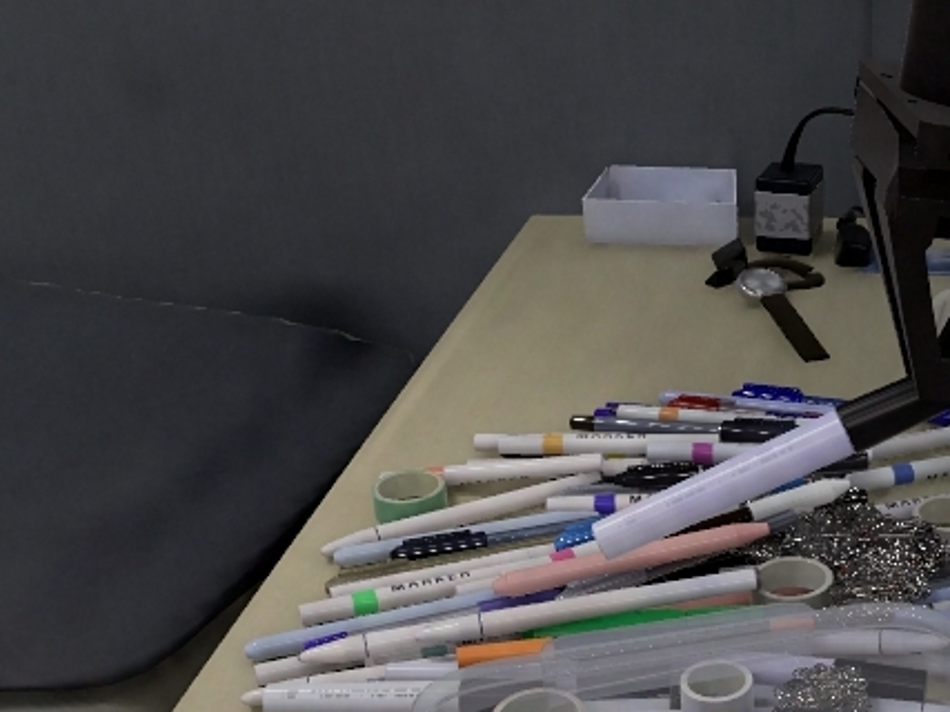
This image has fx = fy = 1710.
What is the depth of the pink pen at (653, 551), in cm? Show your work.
Real span ~ 14.6 cm
Edges: (494, 588), (767, 526)
Span in pixels = sqrt((767 - 494)**2 + (588 - 526)**2) = 280 px
Distance = focal length * real span / span in pixels = 1710 * 14.6 / 280 = 89.2 cm
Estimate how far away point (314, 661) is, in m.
0.845
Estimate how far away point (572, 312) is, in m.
1.294
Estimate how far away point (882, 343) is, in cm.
122.1
